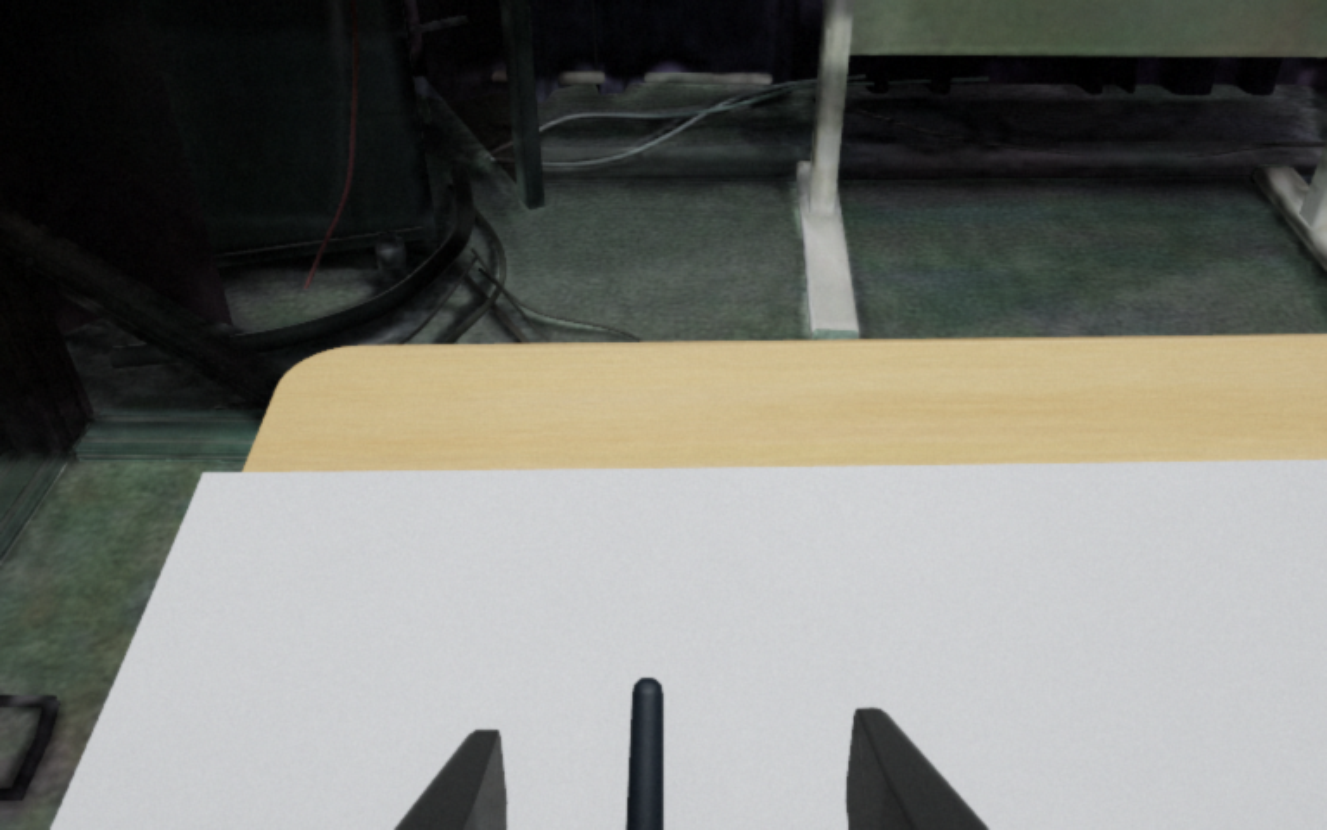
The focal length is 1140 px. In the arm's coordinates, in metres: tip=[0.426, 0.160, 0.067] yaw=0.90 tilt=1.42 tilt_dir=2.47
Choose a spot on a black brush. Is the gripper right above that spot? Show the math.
Black brush: at (648, 744)
Spot straight below the gripper: below the image
Offset right in the image ≈ -0.003 m
Offset up in the image ≈ 0.012 m
Image right, in the arm's axes = (cos(yaw), sin(yaw)) = (cos(0.90), sin(0.90)) = (0.622, 0.783)
Image up, in the arm's axes = (-sin(yaw), cos(yaw)) = (-0.783, 0.622)
Move = offset right * image right + offset up * image up = -0.003 * (0.622, 0.783) + 0.012 * (-0.783, 0.622) = (-0.011, 0.005) m
Target = tip + move = (0.426, 0.160) + (-0.011, 0.005) = (0.415, 0.165) m
Length of the move = sqrt((-0.011)^2 + 0.005^2) = 0.012 m
Lined up (within 0.02 m)? 0.012 < 0.02, so yes
